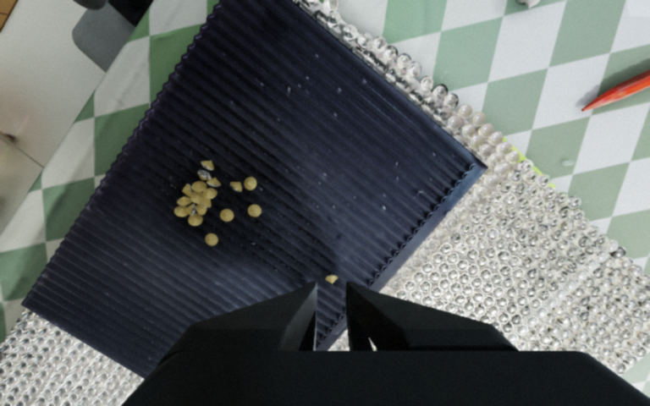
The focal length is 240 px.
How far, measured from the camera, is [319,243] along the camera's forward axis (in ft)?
0.401

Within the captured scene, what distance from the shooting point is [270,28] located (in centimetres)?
10.5

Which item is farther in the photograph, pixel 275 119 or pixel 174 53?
pixel 174 53

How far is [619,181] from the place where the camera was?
14.5 cm

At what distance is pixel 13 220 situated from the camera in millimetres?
148

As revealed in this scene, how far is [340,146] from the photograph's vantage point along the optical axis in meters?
0.114

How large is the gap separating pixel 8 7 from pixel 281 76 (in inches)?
51.39

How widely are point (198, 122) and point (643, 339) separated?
26.4 centimetres

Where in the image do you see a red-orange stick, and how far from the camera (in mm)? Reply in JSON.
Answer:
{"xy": [634, 81], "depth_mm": 128}

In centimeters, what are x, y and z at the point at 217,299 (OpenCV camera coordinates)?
(-5.6, 5.1, 12.6)

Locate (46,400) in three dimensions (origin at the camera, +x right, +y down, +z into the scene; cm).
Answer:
(-16.5, 11.7, 14.3)

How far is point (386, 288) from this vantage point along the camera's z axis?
132 mm

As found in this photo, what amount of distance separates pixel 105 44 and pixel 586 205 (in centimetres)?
93.8

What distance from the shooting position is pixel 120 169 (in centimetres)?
11.3

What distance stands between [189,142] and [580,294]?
21.7 cm

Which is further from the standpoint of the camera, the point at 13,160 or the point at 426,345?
the point at 13,160

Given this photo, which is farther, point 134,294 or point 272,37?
point 134,294

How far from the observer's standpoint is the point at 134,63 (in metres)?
0.133
